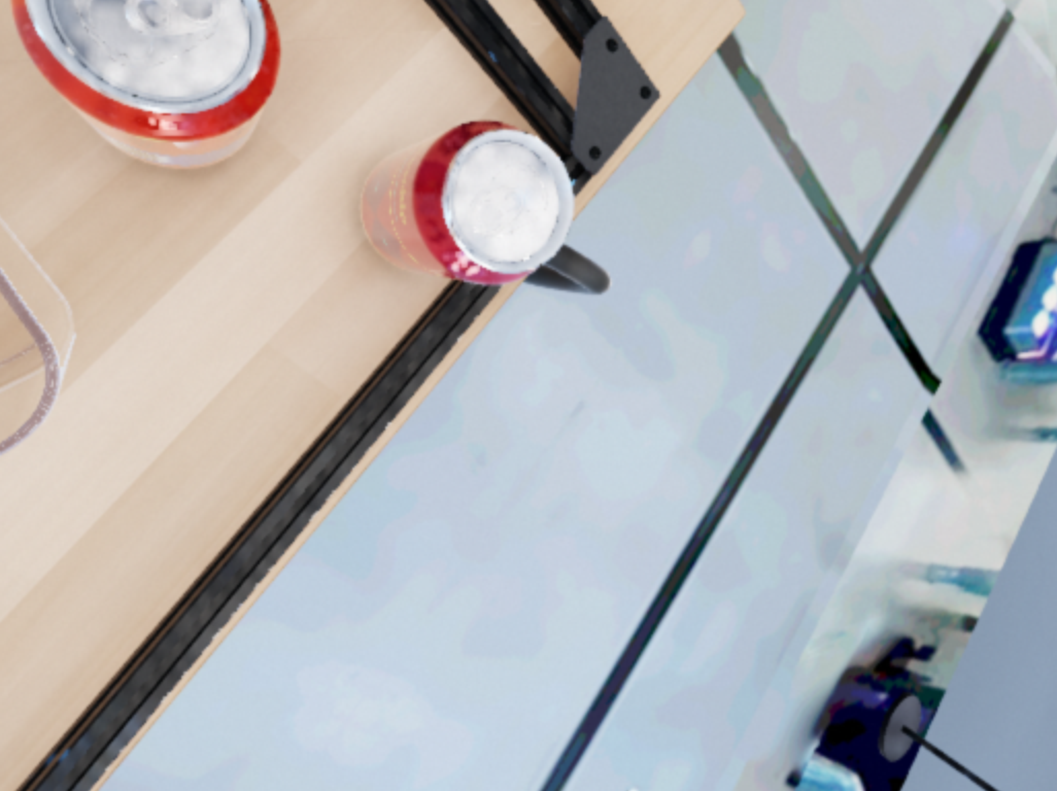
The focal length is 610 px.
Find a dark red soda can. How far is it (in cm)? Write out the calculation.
Pixel: (470, 213)
Edges: (454, 280), (481, 119)
Span in pixels = sqrt((481 - 454)^2 + (280 - 119)^2) = 163 px
Physical span: about 6.3 cm
Distance from the camera = focal length * physical span / span in pixels = 610 * 6.3 / 163 = 23.6 cm
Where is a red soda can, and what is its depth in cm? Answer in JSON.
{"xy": [157, 21], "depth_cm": 17.0}
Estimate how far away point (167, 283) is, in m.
0.276
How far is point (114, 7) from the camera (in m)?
0.165
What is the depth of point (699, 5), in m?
0.423
